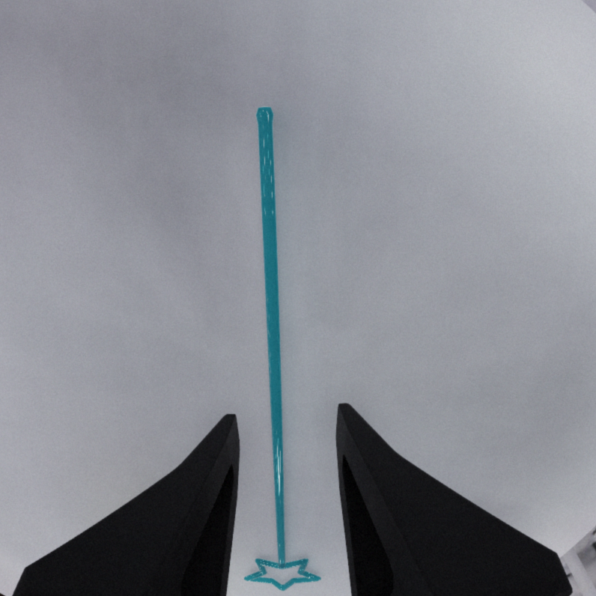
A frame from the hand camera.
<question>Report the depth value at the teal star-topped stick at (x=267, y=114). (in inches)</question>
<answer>3.7 inches</answer>
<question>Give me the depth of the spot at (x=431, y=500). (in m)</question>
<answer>0.055 meters</answer>
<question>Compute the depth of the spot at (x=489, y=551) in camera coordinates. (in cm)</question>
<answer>4.0 centimeters</answer>
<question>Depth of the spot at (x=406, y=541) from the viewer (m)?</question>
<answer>0.046 meters</answer>
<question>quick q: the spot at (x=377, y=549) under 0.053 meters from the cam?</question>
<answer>No</answer>
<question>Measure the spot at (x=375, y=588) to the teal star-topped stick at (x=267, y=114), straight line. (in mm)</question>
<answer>122 millimeters</answer>
